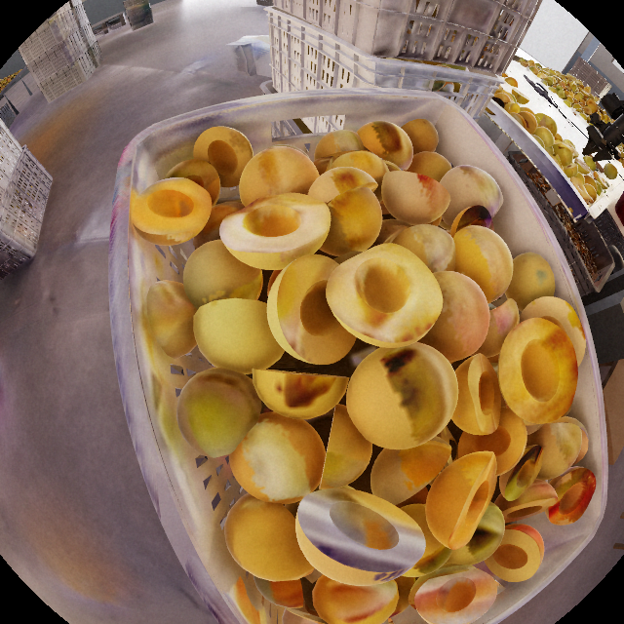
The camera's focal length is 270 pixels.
What's the length of the vector from point column 451, row 404 to point column 274, row 415 (mm)?
100
What's the depth of point column 451, row 404 in this frame (mm)?
123
Any idea how far point column 439, row 528 is from point column 259, row 582 (mm)?
128
i need the depth for point column 439, row 528
In mm, please.
101
distance from point column 353, row 448 to point column 171, row 201 (mm)?
223
How far into the scene is point column 255, row 116, counting from the camera (mm)?
203
